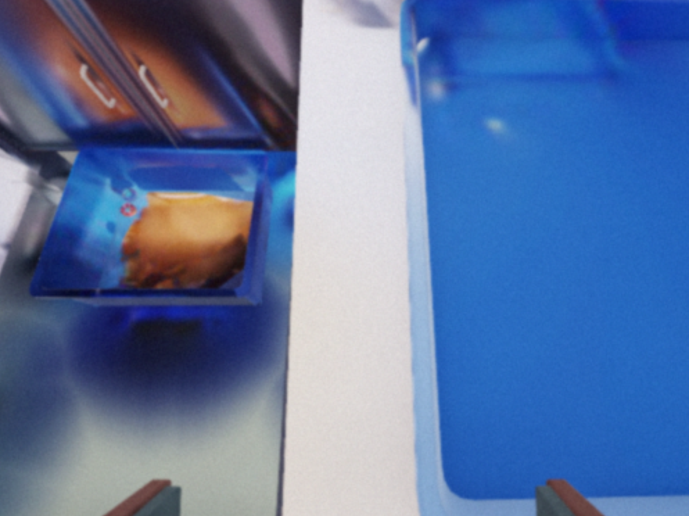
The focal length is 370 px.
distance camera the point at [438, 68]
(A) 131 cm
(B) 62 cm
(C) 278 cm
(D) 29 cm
(D)
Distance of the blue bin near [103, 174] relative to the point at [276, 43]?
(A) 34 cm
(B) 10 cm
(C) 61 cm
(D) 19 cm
(C)
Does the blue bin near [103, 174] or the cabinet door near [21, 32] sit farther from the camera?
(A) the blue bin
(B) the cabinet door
(A)
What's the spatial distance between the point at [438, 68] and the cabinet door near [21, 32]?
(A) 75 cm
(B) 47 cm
(A)
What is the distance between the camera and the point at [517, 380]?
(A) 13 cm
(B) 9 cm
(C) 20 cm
(C)
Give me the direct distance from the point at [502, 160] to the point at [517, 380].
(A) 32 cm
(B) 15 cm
(B)
